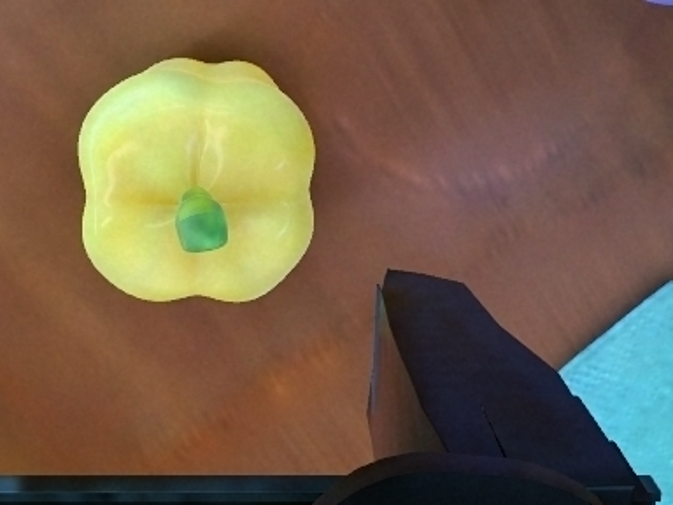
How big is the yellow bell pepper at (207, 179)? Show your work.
Physical size ≈ 4.3 cm
Edges: (84, 179), (310, 179)
Size in pixels = 310 − 84 = 226 px
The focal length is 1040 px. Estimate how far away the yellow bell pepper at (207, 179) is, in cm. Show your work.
Depth = focal length × physical size ÷ size in pixels = 1040 × 4.3 ÷ 226 = 19.8 cm
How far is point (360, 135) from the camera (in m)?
0.243
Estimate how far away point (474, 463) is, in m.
0.086
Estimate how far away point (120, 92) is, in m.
0.193
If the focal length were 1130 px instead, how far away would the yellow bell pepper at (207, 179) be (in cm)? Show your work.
Depth = focal length × physical size ÷ size in pixels = 1130 × 4.3 ÷ 226 = 21.5 cm
